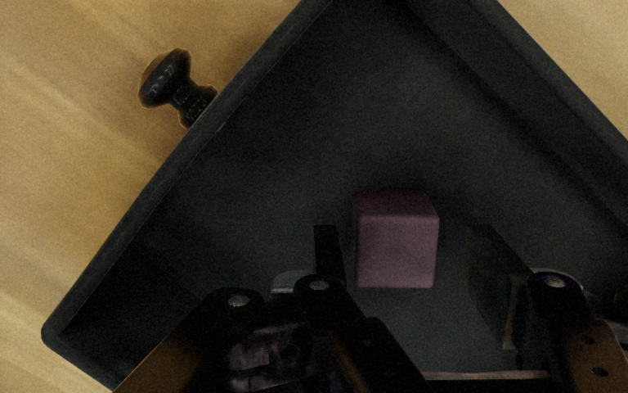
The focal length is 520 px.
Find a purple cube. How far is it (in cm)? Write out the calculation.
Pixel: (378, 250)
Edge pixels: (393, 287), (395, 190)
Apparent size = √((395 - 393)² + (287 - 190)²) = 97 px
Physical size ≈ 3.3 cm
Distance from the camera = focal length · physical size / apparent size = 520 · 3.3 / 97 = 17.7 cm
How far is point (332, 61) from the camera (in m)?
0.17
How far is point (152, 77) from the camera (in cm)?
14.0
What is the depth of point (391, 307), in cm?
19.7
